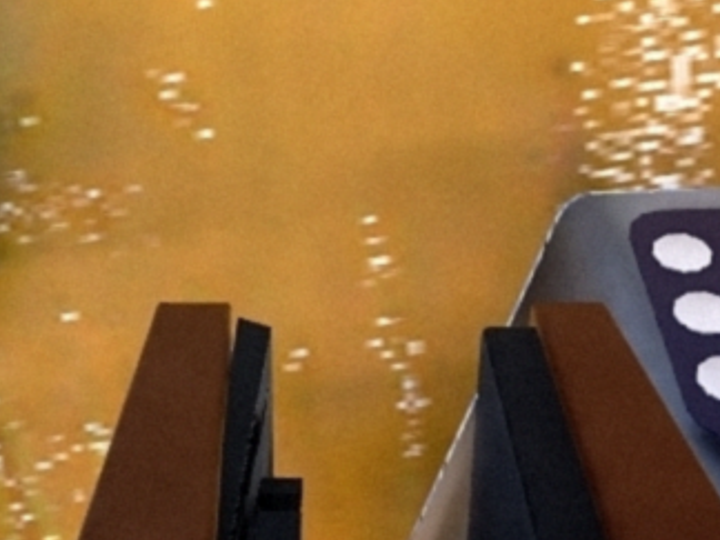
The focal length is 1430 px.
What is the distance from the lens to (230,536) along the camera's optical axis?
0.064m

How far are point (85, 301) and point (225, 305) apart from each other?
0.551ft

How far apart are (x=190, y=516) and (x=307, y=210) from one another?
179mm

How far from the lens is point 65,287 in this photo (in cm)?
24.4

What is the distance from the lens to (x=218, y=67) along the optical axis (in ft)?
0.762

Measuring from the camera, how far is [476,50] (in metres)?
0.234

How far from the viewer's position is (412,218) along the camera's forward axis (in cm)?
24.3

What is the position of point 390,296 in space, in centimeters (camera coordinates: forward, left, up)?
(24.8, -0.5, -0.5)

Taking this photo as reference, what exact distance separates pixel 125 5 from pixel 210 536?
0.580ft

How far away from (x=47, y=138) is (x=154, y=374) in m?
0.167

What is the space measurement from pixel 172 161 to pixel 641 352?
0.099 meters

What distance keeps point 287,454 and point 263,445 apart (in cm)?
18.8

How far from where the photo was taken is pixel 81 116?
0.234m

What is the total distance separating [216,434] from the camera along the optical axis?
0.229 feet

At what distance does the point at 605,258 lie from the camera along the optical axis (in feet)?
0.586

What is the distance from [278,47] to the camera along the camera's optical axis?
23.2cm

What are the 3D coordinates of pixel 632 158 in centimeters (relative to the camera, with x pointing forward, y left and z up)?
(24.2, -4.5, 1.9)

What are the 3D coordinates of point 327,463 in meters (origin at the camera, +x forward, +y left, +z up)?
(0.258, 0.006, -0.035)
